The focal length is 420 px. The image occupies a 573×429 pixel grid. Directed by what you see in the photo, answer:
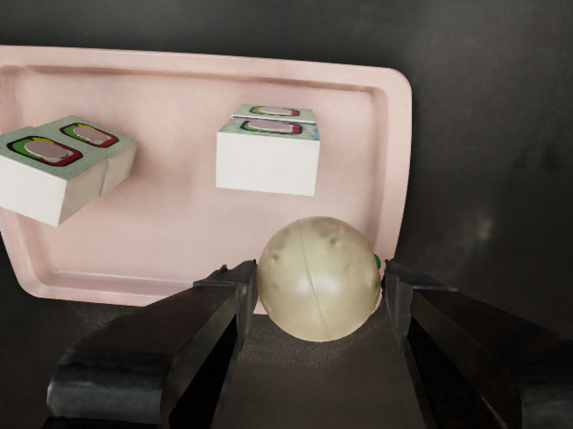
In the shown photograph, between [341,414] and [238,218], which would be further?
[341,414]

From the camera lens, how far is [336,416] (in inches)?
11.96

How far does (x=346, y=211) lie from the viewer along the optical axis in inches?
9.24

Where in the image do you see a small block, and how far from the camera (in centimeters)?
[262,145], 14.7 centimeters

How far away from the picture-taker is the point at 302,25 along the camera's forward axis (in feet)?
0.66

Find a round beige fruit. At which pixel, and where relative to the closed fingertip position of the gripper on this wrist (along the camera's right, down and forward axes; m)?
(305, 257), offset (-0.005, -0.006, -0.023)

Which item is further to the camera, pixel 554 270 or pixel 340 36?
pixel 554 270

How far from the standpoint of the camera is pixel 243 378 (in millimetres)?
293

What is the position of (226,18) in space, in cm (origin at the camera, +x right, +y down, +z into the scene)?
(-2.9, -9.5, 20.1)

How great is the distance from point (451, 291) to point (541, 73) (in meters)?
0.15

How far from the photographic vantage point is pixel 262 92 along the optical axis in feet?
0.69

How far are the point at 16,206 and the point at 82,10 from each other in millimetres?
105

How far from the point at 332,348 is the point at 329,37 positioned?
19.2cm

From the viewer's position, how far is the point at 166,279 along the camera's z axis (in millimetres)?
255

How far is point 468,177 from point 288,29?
123mm

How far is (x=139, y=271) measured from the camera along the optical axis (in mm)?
254

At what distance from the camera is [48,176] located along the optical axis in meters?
0.15

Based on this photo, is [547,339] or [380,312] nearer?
[547,339]

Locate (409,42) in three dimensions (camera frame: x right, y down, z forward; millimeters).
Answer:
(60, -84, 203)
